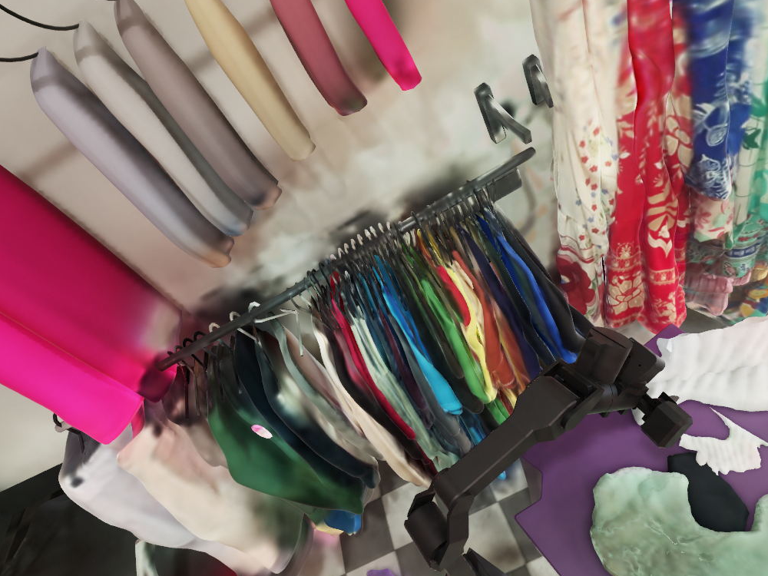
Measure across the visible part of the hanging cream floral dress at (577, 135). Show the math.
True size ≈ 10.3 cm
Edges: (551, 138), (599, 133)
Size in pixels = √((599 - 551)² + (138 - 133)²) = 48 px
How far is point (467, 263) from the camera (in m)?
1.01
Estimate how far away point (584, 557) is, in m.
0.84
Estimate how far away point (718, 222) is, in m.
0.86
